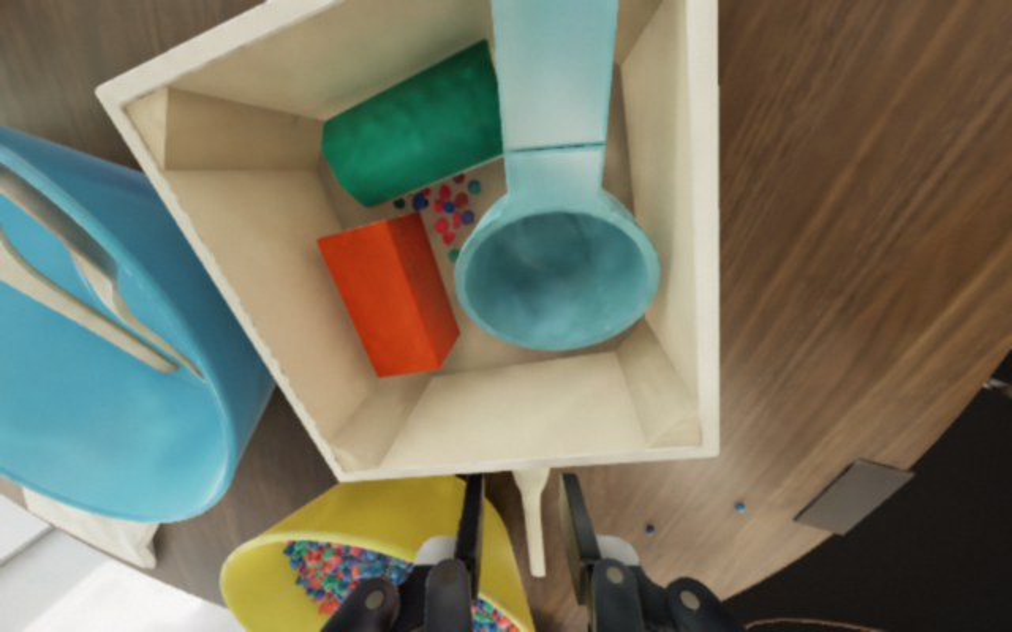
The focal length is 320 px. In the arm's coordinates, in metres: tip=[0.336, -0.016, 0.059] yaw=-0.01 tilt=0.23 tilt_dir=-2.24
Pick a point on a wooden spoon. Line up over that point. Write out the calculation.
Wooden spoon: at (16, 269)
Going straight down, the gripper lands at: (528, 435)
Offset right in the picture ≈ -0.197 m
Offset up in the picture ≈ 0.091 m
Picture right, in the arm's axes = (cos(yaw), sin(yaw)) = (cos(-0.01), sin(-0.01)) = (1.000, -0.010)
Picture up, in the arm's axes = (-sin(yaw), cos(yaw)) = (0.010, 1.000)
Move = offset right × picture right + offset up × picture up = -0.197 × (1.000, -0.010) + 0.091 × (0.010, 1.000) = (-0.196, 0.093) m
New position = tip + move = (0.336, -0.016) + (-0.196, 0.093) = (0.140, 0.077) m
Length of the move = √((-0.196)² + 0.093²) = 0.217 m
Lined up before moving (within 0.02 m)? 0.217 ≥ 0.02, so no
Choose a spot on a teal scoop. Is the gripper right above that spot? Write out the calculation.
Teal scoop: at (571, 267)
Going straight down, the gripper lands at: (528, 435)
Offset right in the picture ≈ 0.014 m
Offset up in the picture ≈ 0.090 m
Picture right, in the arm's axes = (cos(yaw), sin(yaw)) = (cos(-0.01), sin(-0.01)) = (1.000, -0.010)
Picture up, in the arm's axes = (-sin(yaw), cos(yaw)) = (0.010, 1.000)
Move = offset right × picture right + offset up × picture up = 0.014 × (1.000, -0.010) + 0.090 × (0.010, 1.000) = (0.015, 0.090) m
New position = tip + move = (0.336, -0.016) + (0.015, 0.090) = (0.351, 0.074) m
Length of the move = √(0.015² + 0.090²) = 0.091 m
Lined up (within 0.02 m)? 0.091 ≥ 0.02, so no
